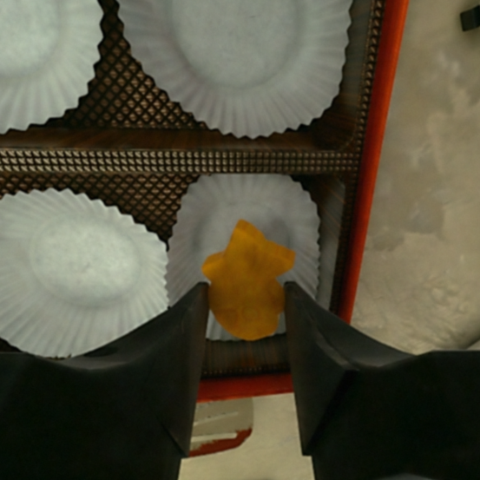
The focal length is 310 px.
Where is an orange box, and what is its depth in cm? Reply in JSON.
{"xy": [388, 42], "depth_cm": 9.8}
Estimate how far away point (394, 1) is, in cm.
9.4
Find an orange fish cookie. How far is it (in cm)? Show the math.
Location: (245, 293)
Opposite edges: (207, 256), (283, 306)
Apparent size = √((283 - 207)² + (306 - 256)²) = 91 px
Physical size ≈ 4.1 cm
Distance from the camera = focal length · physical size / apparent size = 310 · 4.1 / 91 = 14.0 cm
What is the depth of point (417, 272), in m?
0.205
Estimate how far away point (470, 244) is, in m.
0.201
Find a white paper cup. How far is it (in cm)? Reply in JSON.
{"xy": [235, 64], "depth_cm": 13.8}
